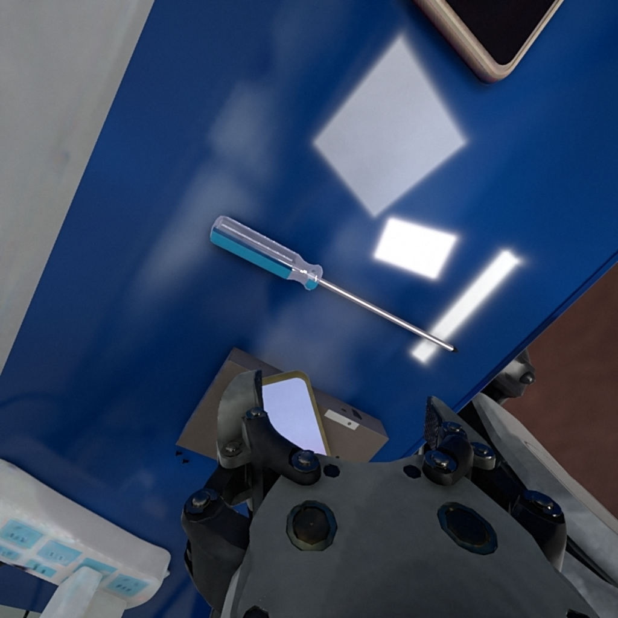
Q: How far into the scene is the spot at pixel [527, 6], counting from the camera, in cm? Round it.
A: 16 cm.
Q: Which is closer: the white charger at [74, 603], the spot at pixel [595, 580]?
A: The spot at pixel [595, 580].
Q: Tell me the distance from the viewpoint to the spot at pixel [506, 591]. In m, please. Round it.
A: 0.05 m.
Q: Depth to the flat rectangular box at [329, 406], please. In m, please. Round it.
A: 0.24 m.
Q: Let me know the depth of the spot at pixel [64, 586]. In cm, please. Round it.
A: 26 cm.
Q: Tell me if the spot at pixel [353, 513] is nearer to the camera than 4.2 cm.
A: No.
